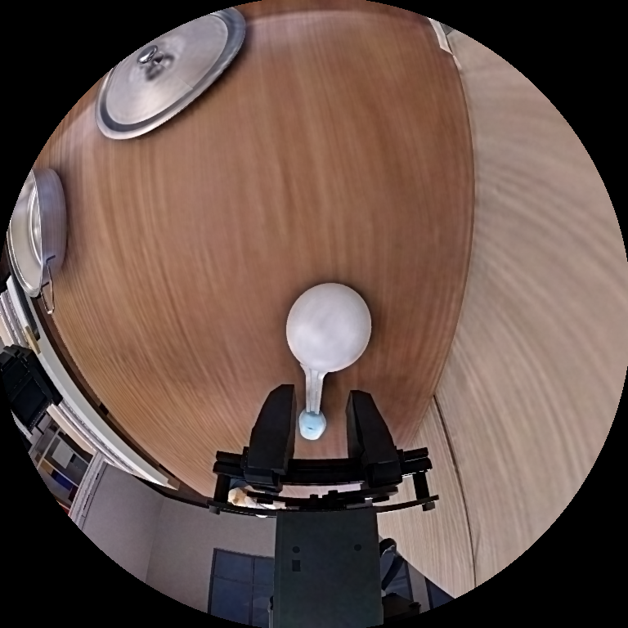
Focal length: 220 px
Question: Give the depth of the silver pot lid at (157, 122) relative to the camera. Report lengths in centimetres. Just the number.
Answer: 5.5

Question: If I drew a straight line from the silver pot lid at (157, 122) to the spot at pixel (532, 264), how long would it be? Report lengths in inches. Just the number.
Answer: 6.9

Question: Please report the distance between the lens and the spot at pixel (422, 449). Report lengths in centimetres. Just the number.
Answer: 8.1

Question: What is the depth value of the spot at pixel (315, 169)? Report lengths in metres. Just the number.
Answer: 0.078

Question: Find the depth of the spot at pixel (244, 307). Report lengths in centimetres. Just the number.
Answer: 10.8

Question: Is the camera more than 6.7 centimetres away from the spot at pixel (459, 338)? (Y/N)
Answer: Y.

